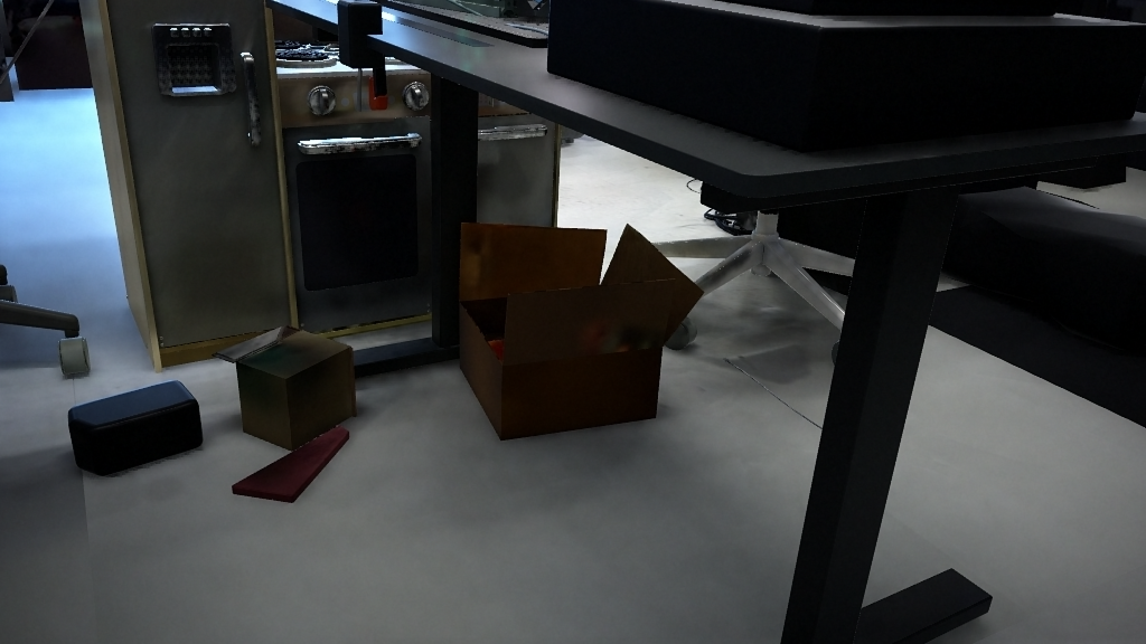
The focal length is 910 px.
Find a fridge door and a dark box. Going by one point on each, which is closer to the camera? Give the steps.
Fridge door: at (219, 289), depth ≈ 178.1 cm
Dark box: at (147, 432), depth ≈ 145.7 cm
Depths: 145.7 < 178.1
Answer: dark box
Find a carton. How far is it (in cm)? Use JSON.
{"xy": [574, 337], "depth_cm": 156.0}
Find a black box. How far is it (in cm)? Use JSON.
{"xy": [764, 81], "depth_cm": 68.1}
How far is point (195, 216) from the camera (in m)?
1.707
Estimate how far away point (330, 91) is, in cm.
174.0
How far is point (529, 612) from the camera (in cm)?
120.6
